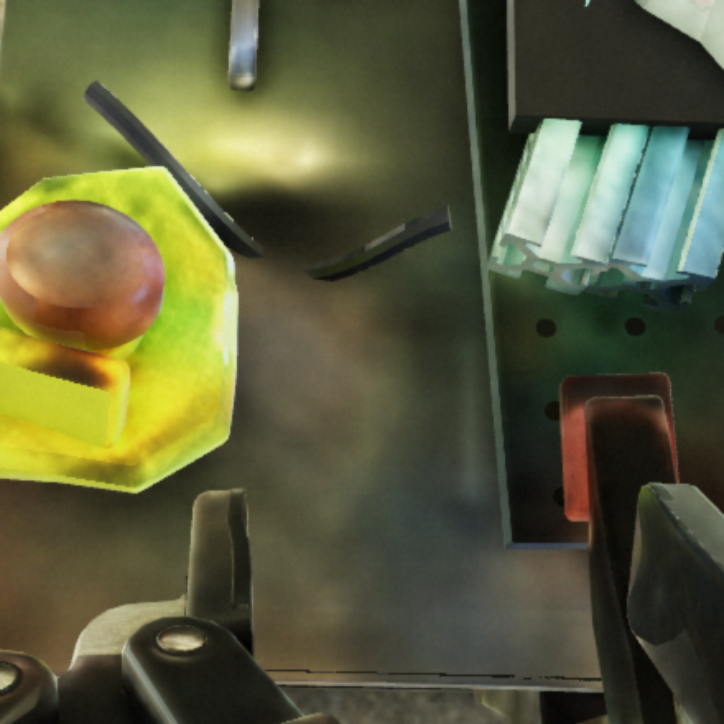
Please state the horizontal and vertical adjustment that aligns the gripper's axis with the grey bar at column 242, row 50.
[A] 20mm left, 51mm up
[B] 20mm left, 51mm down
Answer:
A
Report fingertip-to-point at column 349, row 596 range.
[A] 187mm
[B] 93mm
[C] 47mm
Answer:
A
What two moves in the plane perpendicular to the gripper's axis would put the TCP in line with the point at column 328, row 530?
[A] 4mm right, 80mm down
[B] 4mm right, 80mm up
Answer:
A
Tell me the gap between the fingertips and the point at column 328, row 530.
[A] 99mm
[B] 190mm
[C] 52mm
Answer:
B
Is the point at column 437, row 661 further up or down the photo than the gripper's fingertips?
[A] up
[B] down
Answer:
B
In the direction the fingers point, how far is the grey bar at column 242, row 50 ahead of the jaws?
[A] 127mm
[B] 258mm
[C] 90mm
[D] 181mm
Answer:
B
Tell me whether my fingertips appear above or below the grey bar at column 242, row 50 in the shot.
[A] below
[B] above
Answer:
A
